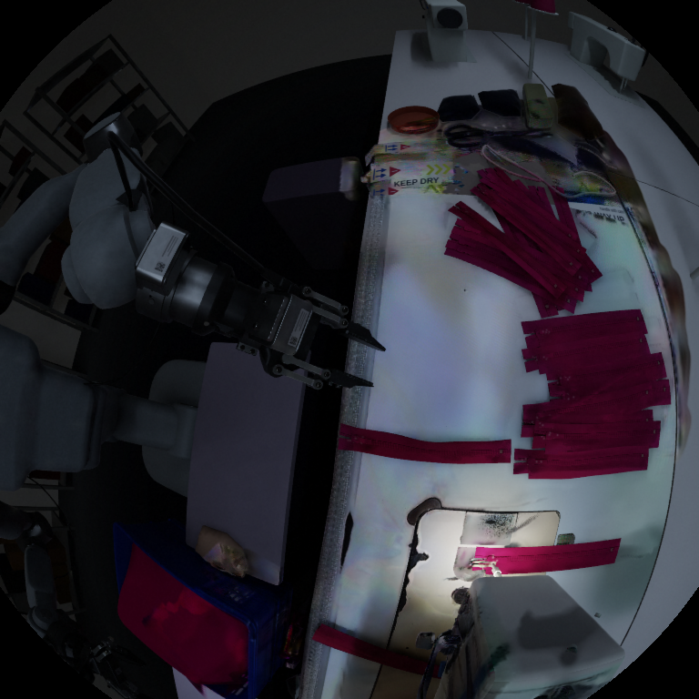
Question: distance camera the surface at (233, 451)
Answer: About 714 millimetres.

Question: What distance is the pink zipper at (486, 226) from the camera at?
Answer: About 379 millimetres.

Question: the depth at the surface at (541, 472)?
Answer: About 273 millimetres.

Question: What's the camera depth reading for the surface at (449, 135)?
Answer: About 456 millimetres.

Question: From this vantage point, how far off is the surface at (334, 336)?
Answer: About 1242 millimetres.

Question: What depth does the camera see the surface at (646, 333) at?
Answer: About 270 millimetres.

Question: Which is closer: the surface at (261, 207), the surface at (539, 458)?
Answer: The surface at (539, 458).

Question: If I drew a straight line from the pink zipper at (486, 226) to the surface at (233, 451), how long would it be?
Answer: About 774 millimetres.

